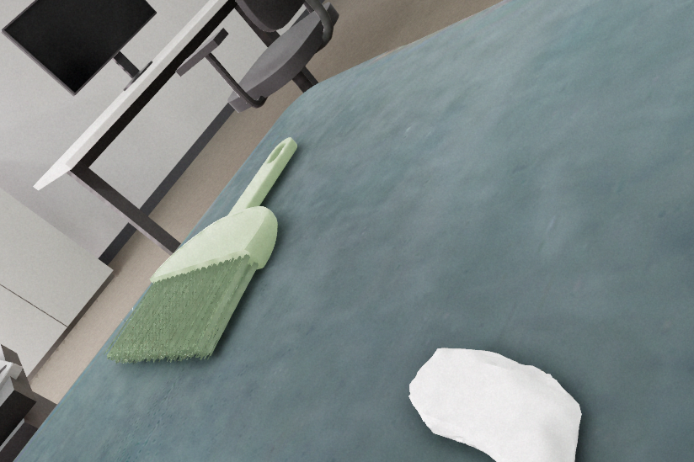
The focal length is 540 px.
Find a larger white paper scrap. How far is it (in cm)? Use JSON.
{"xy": [543, 454], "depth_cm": 11.9}
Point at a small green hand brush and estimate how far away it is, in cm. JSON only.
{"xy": [204, 262], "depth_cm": 33.1}
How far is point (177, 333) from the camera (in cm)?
29.6
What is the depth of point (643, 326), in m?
0.14
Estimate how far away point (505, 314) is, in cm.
16.9
